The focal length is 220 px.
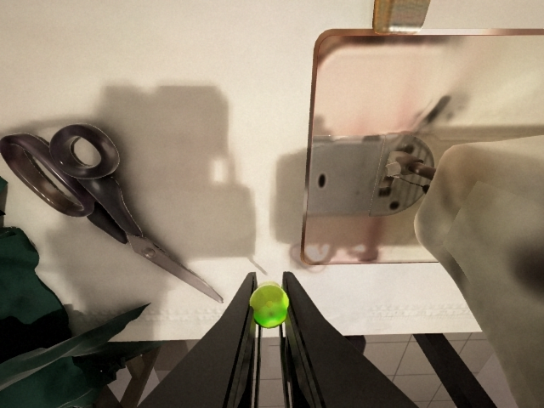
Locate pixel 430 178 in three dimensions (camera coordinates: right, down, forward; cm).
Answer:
(9.3, -1.5, 13.1)

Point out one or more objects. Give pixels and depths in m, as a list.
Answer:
- black handled scissors [108,193]: 0.168 m

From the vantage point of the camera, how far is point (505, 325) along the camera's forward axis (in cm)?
7.0

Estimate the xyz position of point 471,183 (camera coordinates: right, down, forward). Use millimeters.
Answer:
(74, -8, 83)

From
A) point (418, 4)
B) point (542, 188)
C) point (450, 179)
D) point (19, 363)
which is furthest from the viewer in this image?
point (19, 363)

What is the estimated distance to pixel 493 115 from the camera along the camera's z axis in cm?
16.3

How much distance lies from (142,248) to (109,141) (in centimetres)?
9.2

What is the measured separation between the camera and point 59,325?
245 millimetres

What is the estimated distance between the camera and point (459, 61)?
0.147 m

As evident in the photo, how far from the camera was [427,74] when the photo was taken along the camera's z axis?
0.492 feet

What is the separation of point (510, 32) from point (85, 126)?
27.8cm

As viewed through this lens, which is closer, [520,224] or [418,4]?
[520,224]

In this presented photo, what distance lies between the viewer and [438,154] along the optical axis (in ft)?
0.572

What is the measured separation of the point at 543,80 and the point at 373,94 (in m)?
0.116

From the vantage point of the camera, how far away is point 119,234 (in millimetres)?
187

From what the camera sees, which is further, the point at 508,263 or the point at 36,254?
the point at 36,254

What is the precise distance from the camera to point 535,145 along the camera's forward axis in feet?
0.266

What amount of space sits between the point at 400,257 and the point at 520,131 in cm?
13.3
